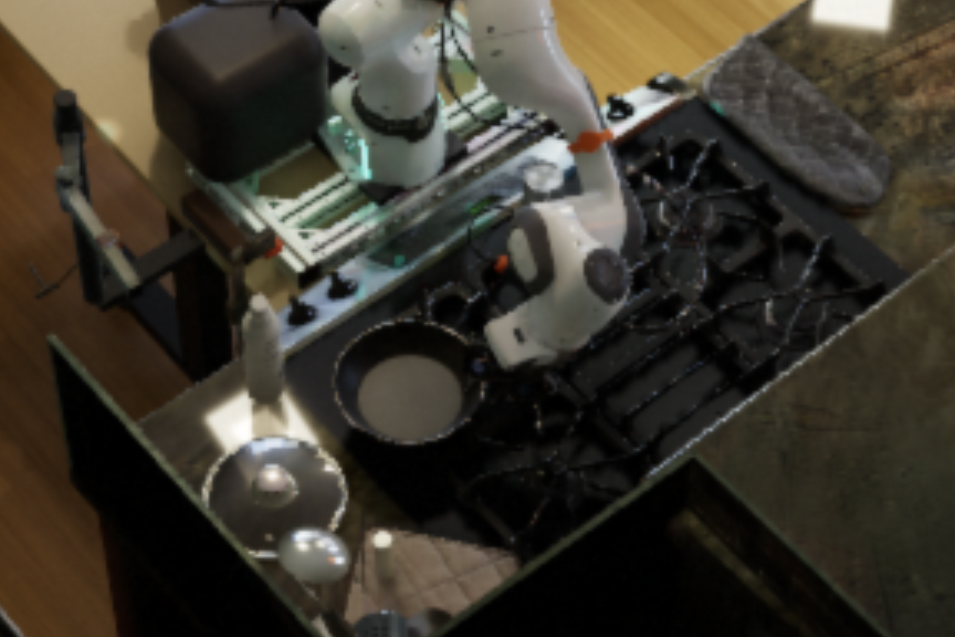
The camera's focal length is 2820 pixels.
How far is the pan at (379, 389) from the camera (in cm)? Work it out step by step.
Actual span ≈ 19.5 cm
Opposite edges: (358, 335), (460, 430)
Span in the image = sqrt((460 - 358)^2 + (430 - 335)^2) = 139 px
Depth = focal length * actual span / span in the image = 2820 * 19.5 / 139 = 395.6 cm
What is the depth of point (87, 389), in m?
3.537
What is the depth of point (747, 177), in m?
4.064
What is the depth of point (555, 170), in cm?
384.9
